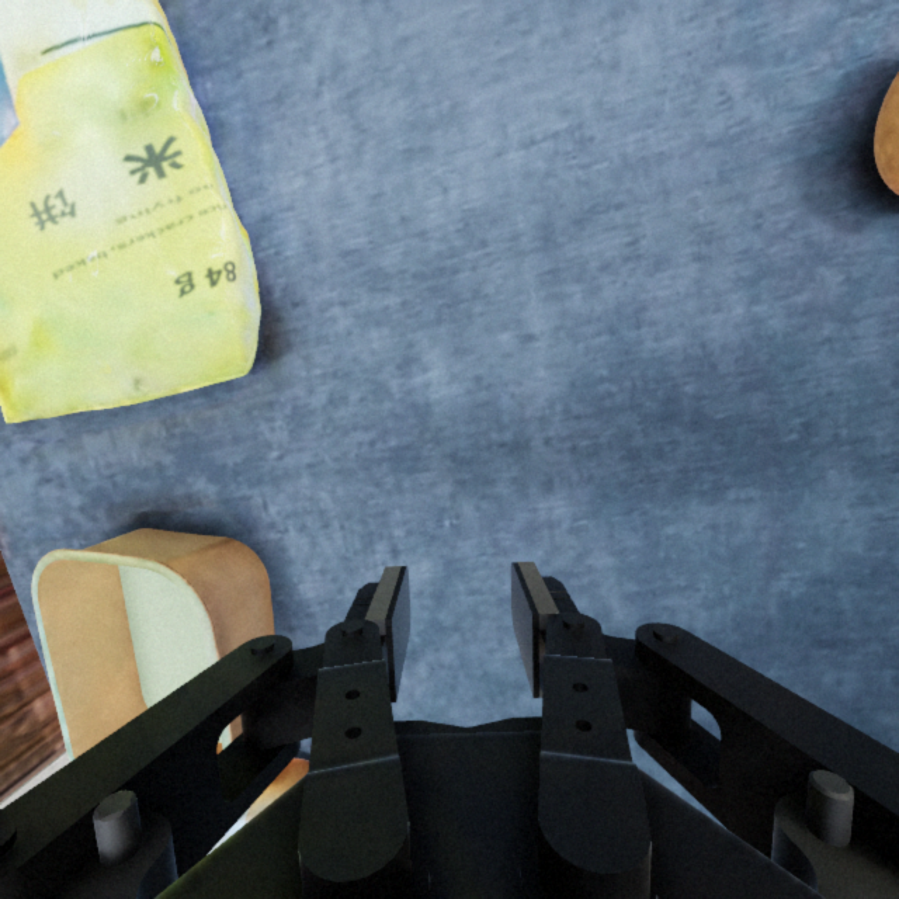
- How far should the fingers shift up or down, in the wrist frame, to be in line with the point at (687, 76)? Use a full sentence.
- For the arm to point straight at the point at (687, 76), its up/down shift in the gripper's own frame is 7.2 in up.
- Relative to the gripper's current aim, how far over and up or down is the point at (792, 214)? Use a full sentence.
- For the TCP to aim directly at the point at (792, 214), the required in-plane correction is 5.1 in to the right and 5.1 in up.
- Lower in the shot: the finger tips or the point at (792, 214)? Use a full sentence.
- The finger tips are lower in the shot.
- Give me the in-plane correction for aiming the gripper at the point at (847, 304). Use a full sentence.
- The end effector points straight at the point at (847, 304) after shifting 6.0 in to the right and 3.8 in up.
